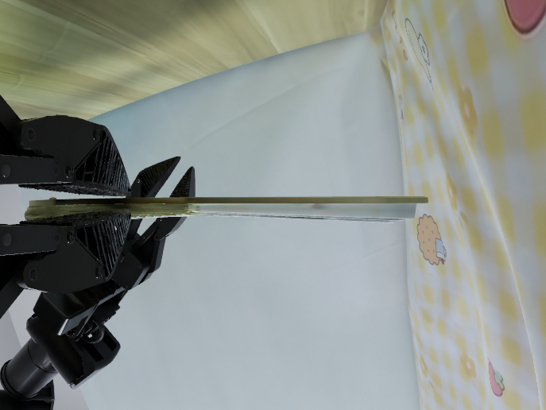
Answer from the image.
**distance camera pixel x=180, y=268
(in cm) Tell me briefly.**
64.3 cm or so.

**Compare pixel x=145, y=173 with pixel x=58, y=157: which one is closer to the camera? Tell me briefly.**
Pixel x=58, y=157 is closer to the camera.

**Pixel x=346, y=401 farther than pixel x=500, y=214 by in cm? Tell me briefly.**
Around 43.1 cm, I think.

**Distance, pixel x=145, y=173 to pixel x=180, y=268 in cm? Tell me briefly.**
They're about 24.5 cm apart.

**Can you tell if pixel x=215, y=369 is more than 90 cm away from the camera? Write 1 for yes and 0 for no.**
0

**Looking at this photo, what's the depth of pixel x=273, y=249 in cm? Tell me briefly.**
The depth is 61.0 cm.

